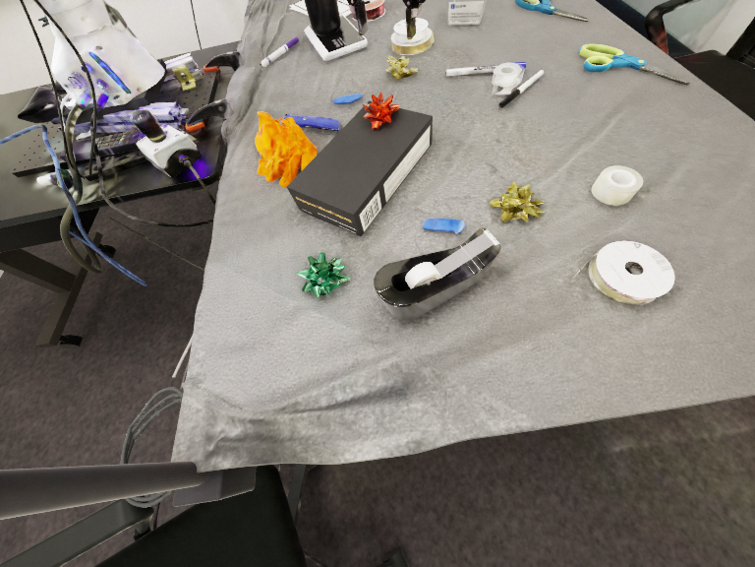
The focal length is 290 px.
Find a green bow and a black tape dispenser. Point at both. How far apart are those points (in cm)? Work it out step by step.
Green bow: at (321, 281), depth ≈ 39.8 cm
Black tape dispenser: at (478, 249), depth ≈ 35.2 cm
Difference across the image ≈ 20.2 cm
Depth difference = 39.8 - 35.2 = 4.6 cm
Distance = sqrt(difference across the image^2 + depth difference^2) = sqrt(20.2^2 + 4.6^2) = 20.7 cm
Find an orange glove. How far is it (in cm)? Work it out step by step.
Pixel: (274, 162)
Edge pixels: (256, 147), (316, 152)
Apparent size = sqrt((316 - 256)^2 + (152 - 147)^2) = 60 px
Physical size ≈ 11.9 cm
Depth = focal length * physical size / apparent size = 290 * 11.9 / 60 = 57.5 cm
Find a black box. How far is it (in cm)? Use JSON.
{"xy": [365, 170], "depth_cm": 45.1}
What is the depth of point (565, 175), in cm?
46.3
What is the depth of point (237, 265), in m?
0.47
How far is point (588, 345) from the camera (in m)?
0.34
